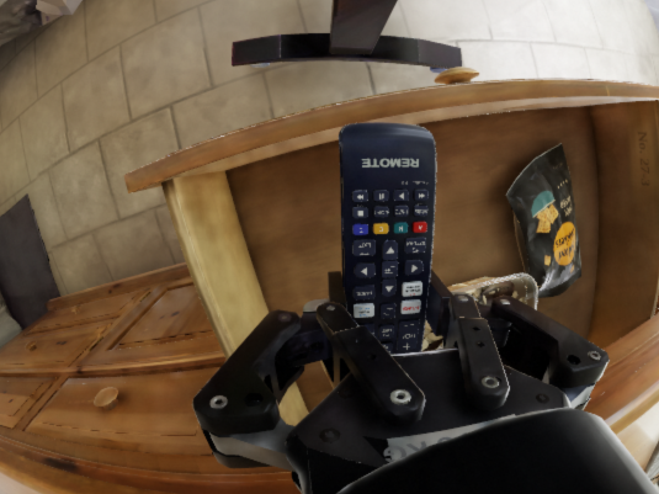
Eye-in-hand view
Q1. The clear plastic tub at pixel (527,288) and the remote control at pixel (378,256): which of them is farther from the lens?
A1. The clear plastic tub is more distant.

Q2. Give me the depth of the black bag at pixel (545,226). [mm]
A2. About 285 mm from the camera.

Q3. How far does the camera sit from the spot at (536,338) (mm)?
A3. Around 100 mm.

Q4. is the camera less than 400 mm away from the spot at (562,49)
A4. No

